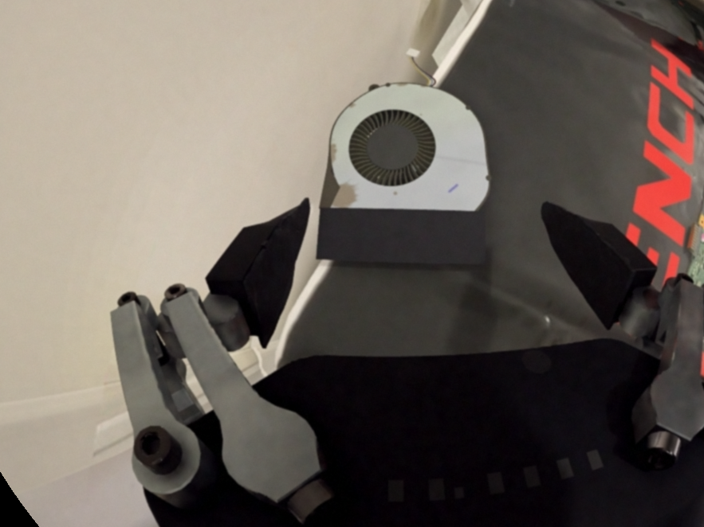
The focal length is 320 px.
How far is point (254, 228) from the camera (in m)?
0.089
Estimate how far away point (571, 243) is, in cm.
9.6
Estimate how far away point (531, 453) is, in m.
0.031
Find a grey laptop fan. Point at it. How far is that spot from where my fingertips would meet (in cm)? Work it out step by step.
Where the fingertips would meet: pixel (424, 196), depth ≈ 13.3 cm
Grey laptop fan: pixel (440, 200), depth ≈ 15.3 cm
Forward = object depth − fingertip depth = 15.3 − 13.3 = 2.0 cm
Right of the fingertips ≈ 1.0 cm
Down from the fingertips ≈ -0.1 cm
Distance = √(forward² + right² + down²) = √(2.0² + 1.0² + (-0.1)²) = 2.2 cm
